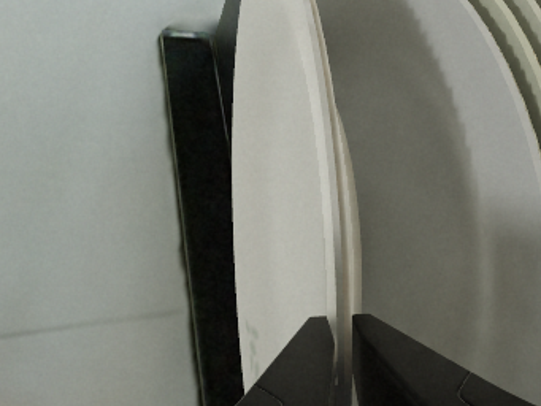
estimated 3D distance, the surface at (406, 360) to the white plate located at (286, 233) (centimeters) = 12
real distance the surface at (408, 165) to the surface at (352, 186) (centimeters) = 4
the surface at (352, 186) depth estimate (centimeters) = 13
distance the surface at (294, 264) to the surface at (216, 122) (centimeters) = 38
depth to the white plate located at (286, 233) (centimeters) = 20
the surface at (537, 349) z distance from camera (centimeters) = 10
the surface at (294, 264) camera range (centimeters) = 18
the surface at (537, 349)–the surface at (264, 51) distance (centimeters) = 14
